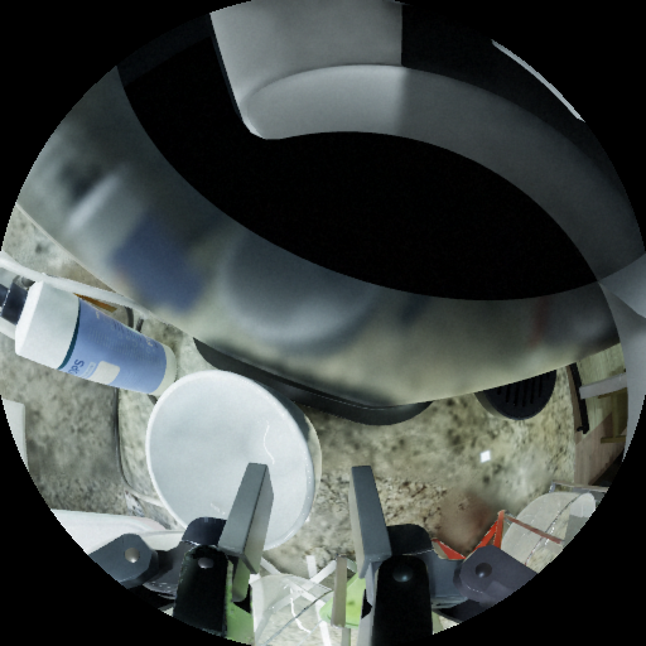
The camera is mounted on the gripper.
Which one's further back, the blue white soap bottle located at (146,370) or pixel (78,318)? The blue white soap bottle located at (146,370) is the more distant one.
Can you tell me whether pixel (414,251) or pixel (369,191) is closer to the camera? Should be pixel (369,191).
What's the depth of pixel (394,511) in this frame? Around 148 millimeters.
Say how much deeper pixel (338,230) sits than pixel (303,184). 31 millimeters behind.
